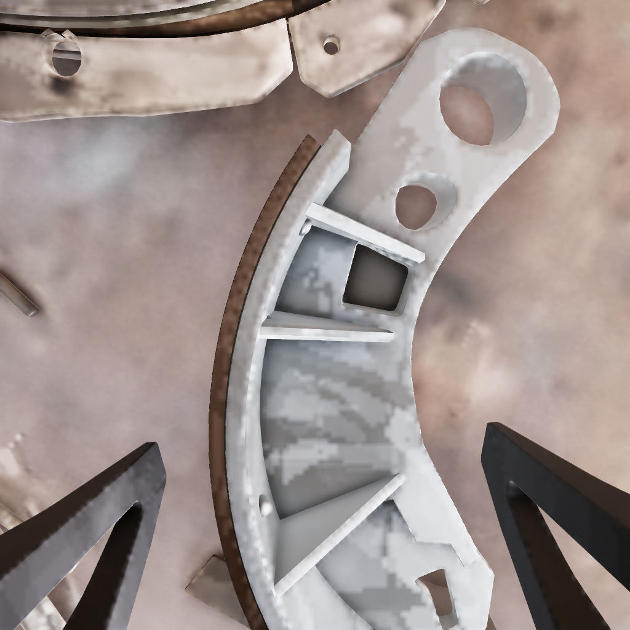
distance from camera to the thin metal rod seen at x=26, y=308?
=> 152 mm
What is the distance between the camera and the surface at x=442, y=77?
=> 99 mm
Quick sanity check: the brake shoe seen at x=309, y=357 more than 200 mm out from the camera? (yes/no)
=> no
